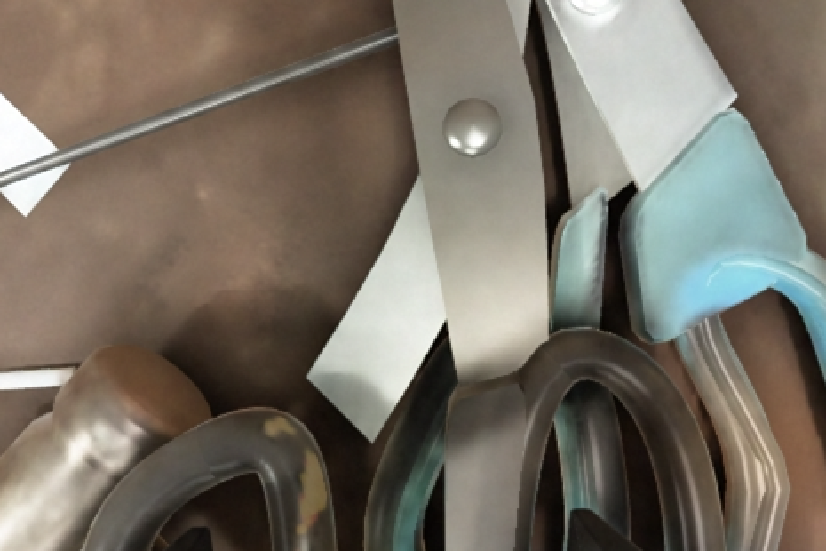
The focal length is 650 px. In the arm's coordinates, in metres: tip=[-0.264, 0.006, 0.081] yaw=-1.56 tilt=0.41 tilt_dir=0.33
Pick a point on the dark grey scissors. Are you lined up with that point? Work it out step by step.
Dark grey scissors: pixel (469, 41)
Spot straight below the gripper: (399, 519)
Error right in the picture ≈ 0.015 m
Error up in the picture ≈ 0.086 m
Picture right, in the arm's axes = (cos(yaw), sin(yaw)) = (cos(-1.56), sin(-1.56)) = (0.011, -1.000)
Picture up, in the arm's axes = (-sin(yaw), cos(yaw)) = (1.000, 0.011)
Move = error right · picture right + error up · picture up = 0.015 · (0.011, -1.000) + 0.086 · (1.000, 0.011) = (0.086, -0.014) m
Target = tip + move = (-0.264, 0.006) + (0.086, -0.014) = (-0.178, -0.008) m
Distance to move = √(0.086² + (-0.014)²) = 0.087 m
Lined up (within 0.02 m)? 0.087 ≥ 0.02, so no
